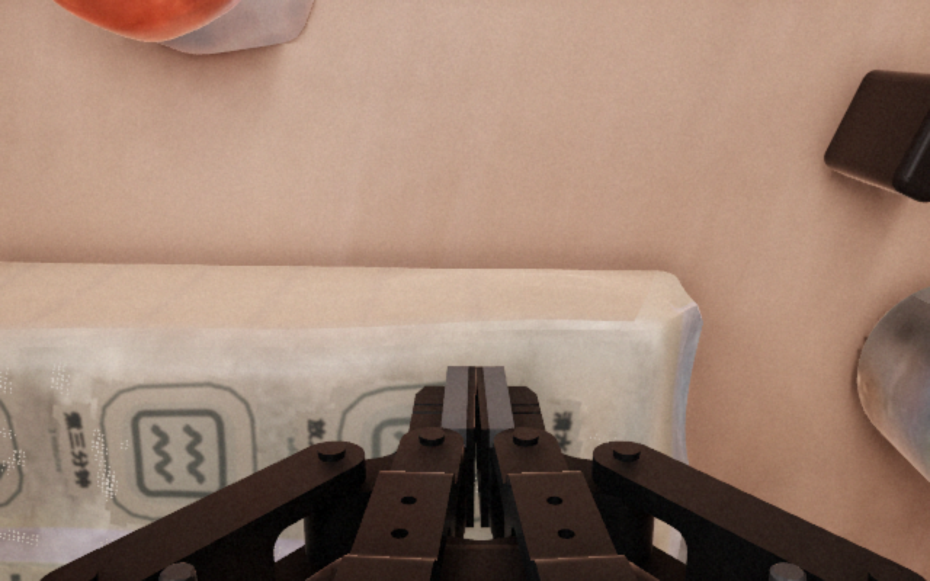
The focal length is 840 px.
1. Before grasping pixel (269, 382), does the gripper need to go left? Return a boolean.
true
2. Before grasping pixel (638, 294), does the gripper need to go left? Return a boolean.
false
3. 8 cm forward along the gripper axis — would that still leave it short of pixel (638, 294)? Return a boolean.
false
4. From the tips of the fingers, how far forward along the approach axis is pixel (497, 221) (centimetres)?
Approximately 8.6 cm.
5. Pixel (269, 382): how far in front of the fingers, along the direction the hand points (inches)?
That'd be 0.3 in.
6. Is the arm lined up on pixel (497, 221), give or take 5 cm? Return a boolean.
true
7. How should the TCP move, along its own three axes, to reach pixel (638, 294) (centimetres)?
Go 4.5 cm to the right, 1.7 cm up and 4.2 cm forward.
